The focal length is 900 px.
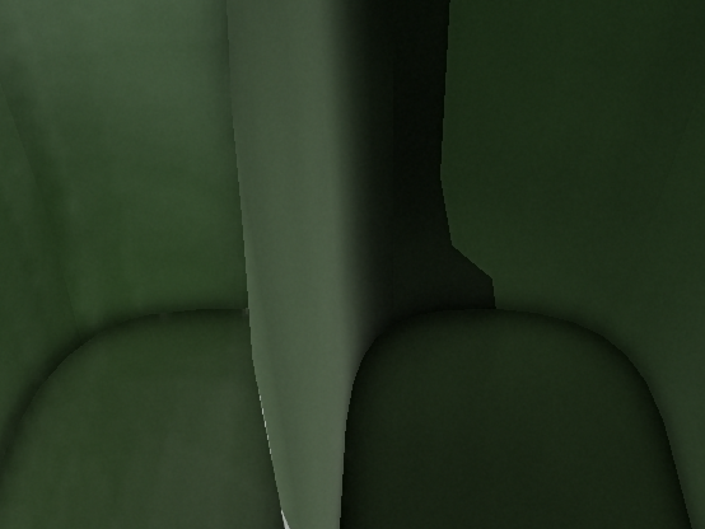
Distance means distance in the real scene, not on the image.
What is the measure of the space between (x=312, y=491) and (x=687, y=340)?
0.099 ft

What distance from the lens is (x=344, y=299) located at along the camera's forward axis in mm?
54

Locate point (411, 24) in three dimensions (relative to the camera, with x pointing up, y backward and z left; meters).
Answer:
(0.013, -0.049, -0.003)

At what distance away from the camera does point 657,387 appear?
60 millimetres

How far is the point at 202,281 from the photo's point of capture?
6.5 cm

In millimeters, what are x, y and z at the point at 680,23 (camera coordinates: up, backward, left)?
(13, -47, -17)

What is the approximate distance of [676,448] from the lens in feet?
0.186

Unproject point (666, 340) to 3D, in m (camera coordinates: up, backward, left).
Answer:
(-0.005, -0.058, -0.021)

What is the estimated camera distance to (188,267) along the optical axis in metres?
0.064

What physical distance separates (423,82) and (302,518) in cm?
2.9

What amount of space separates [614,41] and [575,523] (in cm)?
2.9

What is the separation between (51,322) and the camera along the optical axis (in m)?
0.063

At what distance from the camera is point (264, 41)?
22 millimetres

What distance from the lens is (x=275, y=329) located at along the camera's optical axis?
0.024 meters

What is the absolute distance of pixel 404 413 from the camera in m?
0.061

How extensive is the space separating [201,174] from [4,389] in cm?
1.9

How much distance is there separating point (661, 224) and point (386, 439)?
0.073 ft
